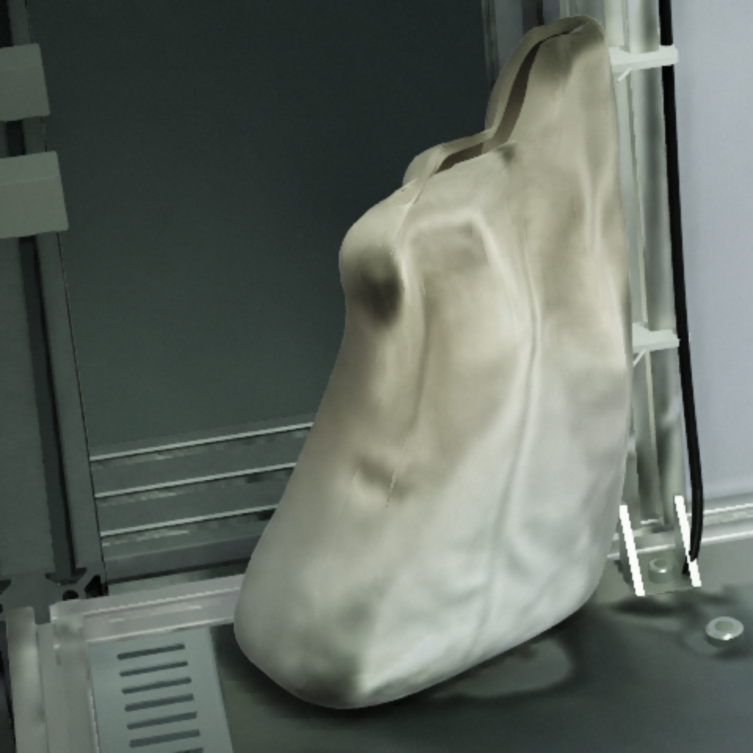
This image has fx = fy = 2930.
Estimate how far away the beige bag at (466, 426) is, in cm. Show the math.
True span ≈ 25.3 cm
Edges: (385, 702), (588, 15)
Apparent span = sqrt((588 - 385)^2 + (702 - 15)^2) = 716 px
Depth = focal length * true span / apparent span = 2930 * 25.3 / 716 = 103.5 cm
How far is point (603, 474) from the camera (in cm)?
106.7
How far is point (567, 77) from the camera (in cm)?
99.3
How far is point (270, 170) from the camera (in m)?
1.455
